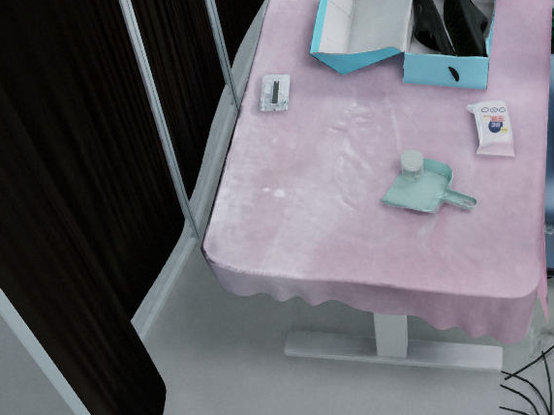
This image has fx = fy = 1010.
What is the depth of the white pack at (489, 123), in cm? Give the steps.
True size ≈ 13.2 cm
Endpoints: (485, 101), (496, 156)
Size in pixels = √((496 − 485)² + (156 − 101)²) = 56 px
Depth = focal length × true size / size in pixels = 1010 × 13.2 / 56 = 238.1 cm
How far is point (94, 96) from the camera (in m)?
2.19
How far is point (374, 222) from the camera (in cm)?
214.2
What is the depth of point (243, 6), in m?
3.19
